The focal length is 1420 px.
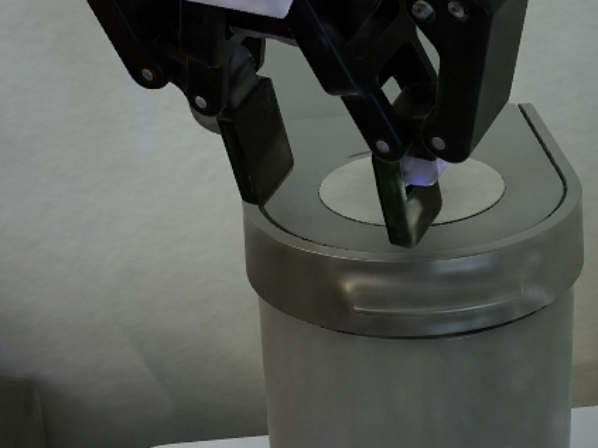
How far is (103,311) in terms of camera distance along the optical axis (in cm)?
108.1

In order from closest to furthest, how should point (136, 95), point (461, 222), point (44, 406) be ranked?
1. point (461, 222)
2. point (136, 95)
3. point (44, 406)

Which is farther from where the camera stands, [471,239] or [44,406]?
[44,406]

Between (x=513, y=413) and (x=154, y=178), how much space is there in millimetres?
619

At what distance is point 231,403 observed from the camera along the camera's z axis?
1121 mm

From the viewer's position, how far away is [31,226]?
1049 mm

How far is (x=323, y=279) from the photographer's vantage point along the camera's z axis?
0.430 metres

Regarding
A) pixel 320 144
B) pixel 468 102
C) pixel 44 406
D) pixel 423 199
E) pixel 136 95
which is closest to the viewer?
pixel 468 102

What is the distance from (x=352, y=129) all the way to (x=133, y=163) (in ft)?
1.740

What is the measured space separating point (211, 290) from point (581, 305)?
288 mm

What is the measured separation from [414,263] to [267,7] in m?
0.187

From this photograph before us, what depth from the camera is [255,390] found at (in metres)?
1.117

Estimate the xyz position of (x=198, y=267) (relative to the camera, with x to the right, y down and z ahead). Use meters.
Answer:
(-0.076, 0.033, 1.070)

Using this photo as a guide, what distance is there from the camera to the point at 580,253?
1.497 ft

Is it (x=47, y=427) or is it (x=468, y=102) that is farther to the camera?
(x=47, y=427)

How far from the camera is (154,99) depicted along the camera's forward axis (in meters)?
1.013

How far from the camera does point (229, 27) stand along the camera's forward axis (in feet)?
1.279

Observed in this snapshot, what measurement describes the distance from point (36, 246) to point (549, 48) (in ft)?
1.323

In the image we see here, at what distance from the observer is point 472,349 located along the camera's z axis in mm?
435

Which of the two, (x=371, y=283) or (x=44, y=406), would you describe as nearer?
(x=371, y=283)

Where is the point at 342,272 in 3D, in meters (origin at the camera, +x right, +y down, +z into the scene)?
(0.013, 0.014, 0.425)

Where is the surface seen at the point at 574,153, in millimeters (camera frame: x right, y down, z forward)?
(204, -52, 1047)

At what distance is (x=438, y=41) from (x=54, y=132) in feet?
2.318
